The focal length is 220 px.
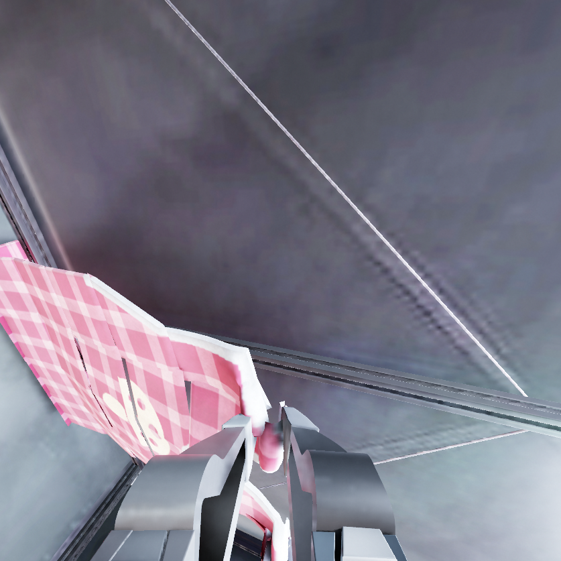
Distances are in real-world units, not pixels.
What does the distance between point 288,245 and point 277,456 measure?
0.162m

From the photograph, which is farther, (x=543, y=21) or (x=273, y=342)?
(x=273, y=342)

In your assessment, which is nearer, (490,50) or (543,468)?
(490,50)

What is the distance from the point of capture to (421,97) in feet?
0.473

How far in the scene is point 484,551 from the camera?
13.15 inches

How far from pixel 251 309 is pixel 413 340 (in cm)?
17.5

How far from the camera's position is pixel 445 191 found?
163 mm

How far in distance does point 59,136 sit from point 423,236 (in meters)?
0.397

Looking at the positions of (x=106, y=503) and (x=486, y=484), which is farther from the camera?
(x=106, y=503)

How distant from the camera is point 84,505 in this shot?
467 millimetres

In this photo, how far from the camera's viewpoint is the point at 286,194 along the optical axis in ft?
0.656

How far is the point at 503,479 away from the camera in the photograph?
0.267m

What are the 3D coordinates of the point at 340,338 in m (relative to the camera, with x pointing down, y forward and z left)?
(0.061, 0.251, -0.068)

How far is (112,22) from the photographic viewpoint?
7.10 inches

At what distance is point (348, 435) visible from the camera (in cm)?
31.7

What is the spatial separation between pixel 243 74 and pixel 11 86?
28.5 centimetres

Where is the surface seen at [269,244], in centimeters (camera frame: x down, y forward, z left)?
(-3.9, 22.8, 1.1)
